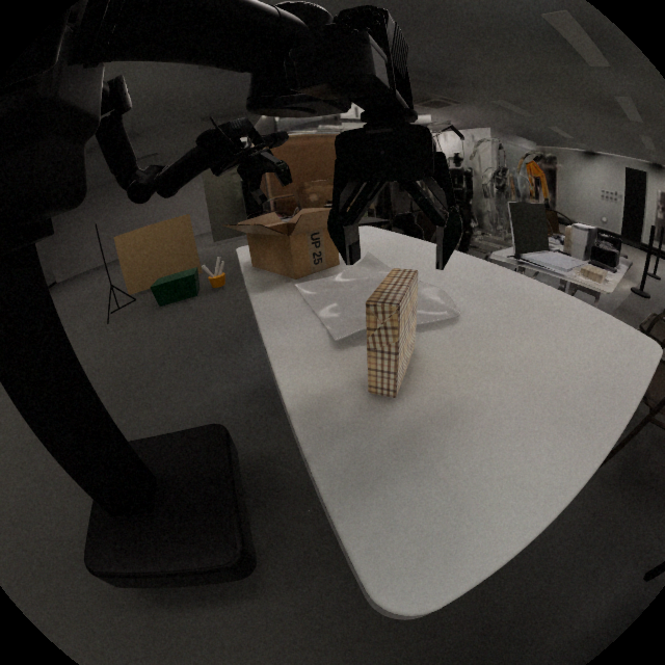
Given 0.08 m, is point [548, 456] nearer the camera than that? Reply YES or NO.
NO
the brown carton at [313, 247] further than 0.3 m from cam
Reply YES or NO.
YES
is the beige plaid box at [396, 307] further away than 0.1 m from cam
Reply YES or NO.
YES
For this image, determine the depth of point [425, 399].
about 0.273 m
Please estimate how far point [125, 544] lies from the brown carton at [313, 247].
about 0.994 m
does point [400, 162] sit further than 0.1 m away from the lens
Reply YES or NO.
YES
